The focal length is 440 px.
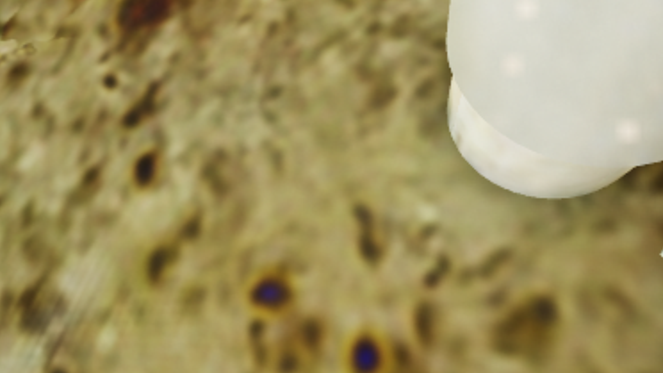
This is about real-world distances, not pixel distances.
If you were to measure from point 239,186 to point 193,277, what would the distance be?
0.067ft

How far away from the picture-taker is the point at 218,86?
0.328ft

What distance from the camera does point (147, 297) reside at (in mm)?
86

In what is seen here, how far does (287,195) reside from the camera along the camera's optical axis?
89 mm

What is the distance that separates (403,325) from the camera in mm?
78

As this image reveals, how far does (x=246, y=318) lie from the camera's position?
0.270ft

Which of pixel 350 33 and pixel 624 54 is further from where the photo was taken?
pixel 350 33

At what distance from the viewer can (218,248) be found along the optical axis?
8.7 cm

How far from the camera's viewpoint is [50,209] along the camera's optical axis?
9.6 cm

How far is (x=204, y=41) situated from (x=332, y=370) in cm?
7.9

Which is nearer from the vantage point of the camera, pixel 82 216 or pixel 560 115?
pixel 560 115

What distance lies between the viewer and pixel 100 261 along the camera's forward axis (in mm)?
90

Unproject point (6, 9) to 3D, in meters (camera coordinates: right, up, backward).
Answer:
(-0.095, 0.051, -0.119)

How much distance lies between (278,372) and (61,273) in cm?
5.1

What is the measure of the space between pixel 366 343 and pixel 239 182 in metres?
0.040

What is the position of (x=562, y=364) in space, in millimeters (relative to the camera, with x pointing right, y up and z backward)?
(36, -28, -73)

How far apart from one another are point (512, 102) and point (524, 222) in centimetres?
3.4

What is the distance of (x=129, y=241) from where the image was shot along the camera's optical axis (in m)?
0.091

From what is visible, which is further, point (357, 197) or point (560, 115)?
point (357, 197)

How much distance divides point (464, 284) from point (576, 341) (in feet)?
0.061

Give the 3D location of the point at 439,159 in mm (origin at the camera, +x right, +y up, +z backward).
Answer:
(21, 5, -87)
